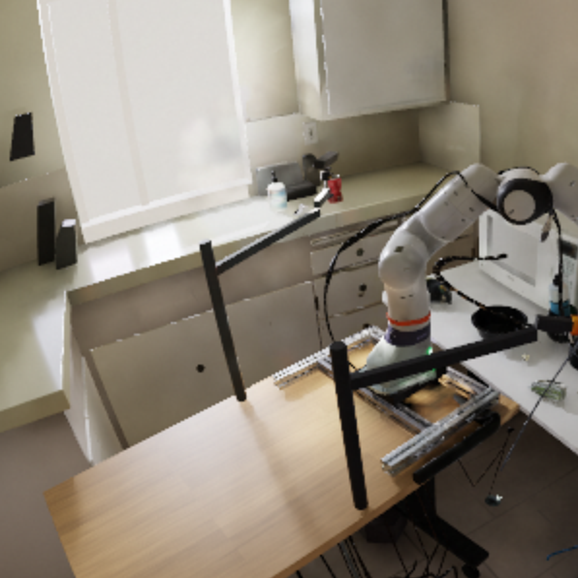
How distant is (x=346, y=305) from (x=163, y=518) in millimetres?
1491

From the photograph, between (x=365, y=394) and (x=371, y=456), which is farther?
(x=365, y=394)

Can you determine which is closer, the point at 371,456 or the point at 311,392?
the point at 371,456

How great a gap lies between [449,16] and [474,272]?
1.270 meters

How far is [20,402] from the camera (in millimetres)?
1394

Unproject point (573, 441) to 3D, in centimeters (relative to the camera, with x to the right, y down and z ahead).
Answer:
(68.1, 37.0, 119.3)

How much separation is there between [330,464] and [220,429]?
1.135 ft

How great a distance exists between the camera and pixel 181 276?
87.08 inches

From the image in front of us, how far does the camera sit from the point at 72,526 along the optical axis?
122.5 cm

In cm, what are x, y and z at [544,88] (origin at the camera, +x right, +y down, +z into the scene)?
(96.9, -81.6, 194.7)

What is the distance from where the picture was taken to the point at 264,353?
2463mm

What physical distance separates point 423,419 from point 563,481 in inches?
42.72

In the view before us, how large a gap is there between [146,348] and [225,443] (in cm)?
94.4

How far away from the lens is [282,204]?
95.41 inches

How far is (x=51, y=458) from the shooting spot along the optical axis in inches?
59.20

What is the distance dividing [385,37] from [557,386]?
172.9 cm

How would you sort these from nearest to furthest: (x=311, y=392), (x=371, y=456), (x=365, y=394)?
(x=371, y=456) < (x=365, y=394) < (x=311, y=392)

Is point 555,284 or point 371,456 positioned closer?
point 371,456

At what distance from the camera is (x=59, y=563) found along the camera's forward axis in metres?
1.637

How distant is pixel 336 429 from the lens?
4.601ft

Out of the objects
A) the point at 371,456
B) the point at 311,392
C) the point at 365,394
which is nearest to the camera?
the point at 371,456

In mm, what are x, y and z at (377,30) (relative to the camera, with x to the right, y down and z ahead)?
(347, -1156, 2290)

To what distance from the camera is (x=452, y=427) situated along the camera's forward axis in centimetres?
128.6
